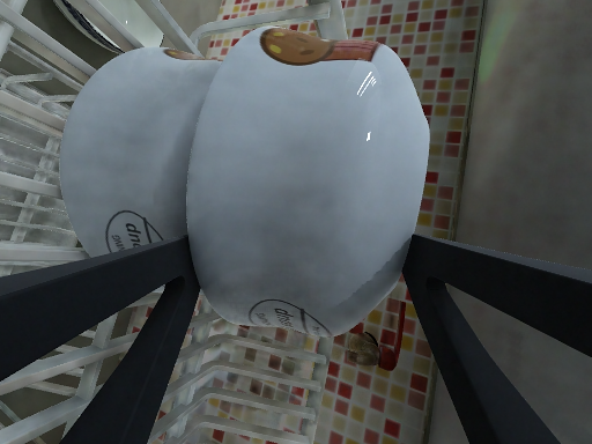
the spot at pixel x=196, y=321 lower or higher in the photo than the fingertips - Lower.
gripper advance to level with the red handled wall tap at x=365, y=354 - 5 inches.
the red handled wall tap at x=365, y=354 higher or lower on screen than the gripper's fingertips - Lower.
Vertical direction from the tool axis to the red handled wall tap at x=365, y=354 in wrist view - Down.
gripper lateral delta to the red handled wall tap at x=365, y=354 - Right by 4 inches.
